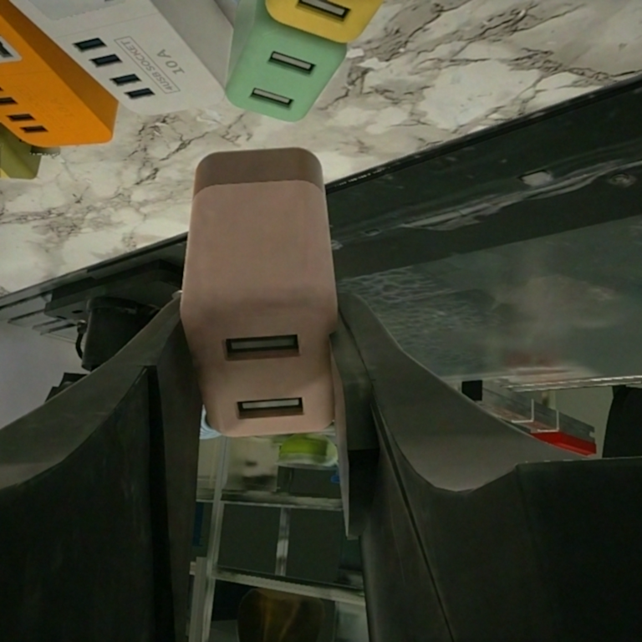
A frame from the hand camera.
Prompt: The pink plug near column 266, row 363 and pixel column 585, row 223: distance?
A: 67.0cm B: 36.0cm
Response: B

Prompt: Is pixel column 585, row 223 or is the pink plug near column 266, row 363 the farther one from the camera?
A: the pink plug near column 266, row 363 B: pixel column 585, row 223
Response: B

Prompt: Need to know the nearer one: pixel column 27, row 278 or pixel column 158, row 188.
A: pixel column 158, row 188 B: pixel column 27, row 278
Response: A

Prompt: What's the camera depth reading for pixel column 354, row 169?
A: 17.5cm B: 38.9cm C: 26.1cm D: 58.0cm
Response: B

